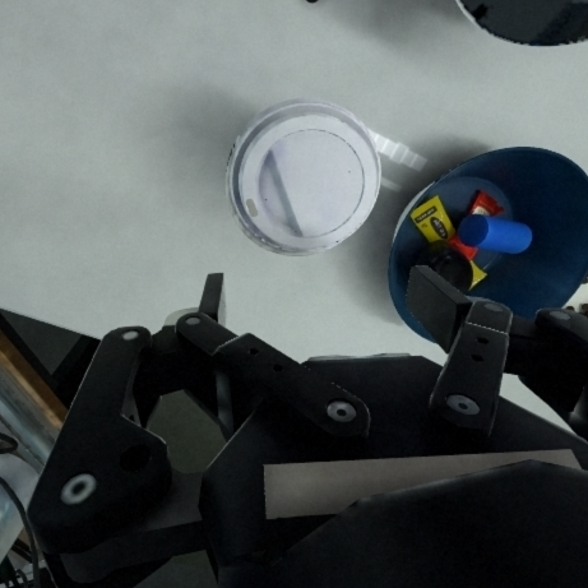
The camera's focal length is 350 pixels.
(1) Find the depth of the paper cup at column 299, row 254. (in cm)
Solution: 22.2 centimeters
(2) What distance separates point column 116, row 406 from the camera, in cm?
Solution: 7.9 centimeters
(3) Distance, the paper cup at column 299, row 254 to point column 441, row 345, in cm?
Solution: 10.6 centimeters
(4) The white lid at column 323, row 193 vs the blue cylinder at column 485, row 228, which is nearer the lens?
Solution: The white lid
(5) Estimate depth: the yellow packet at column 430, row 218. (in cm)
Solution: 33.2 centimeters
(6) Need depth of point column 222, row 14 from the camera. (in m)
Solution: 0.244 meters
